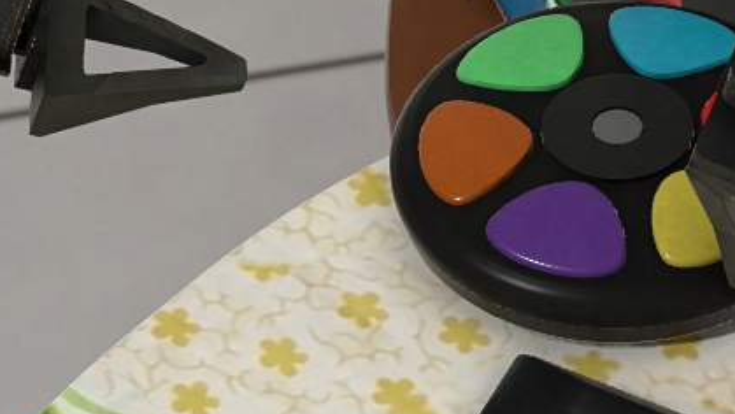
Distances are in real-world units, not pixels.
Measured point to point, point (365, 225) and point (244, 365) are 0.08 m apart.
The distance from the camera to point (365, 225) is 2.22 m.
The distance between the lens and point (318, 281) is 2.20 m.
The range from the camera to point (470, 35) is 2.69 m.
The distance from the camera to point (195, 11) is 3.33 m.
